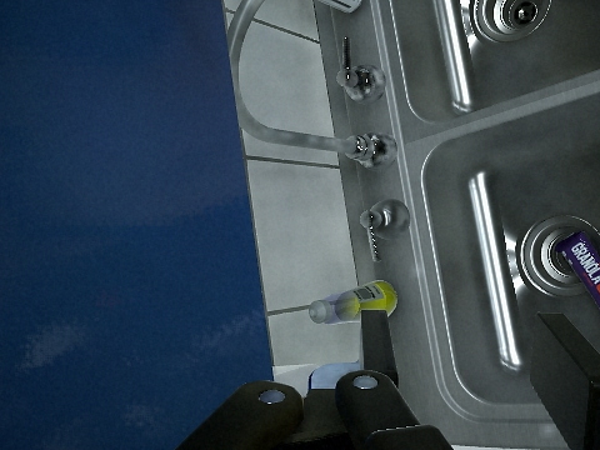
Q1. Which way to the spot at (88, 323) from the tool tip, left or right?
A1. Left

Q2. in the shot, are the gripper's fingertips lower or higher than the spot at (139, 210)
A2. Lower

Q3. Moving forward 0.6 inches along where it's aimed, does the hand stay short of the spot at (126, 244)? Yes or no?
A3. Yes

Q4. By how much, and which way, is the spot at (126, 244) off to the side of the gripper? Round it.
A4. 4 inches to the left

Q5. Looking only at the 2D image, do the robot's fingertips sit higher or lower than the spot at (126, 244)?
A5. Lower

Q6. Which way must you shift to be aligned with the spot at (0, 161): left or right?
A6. Left

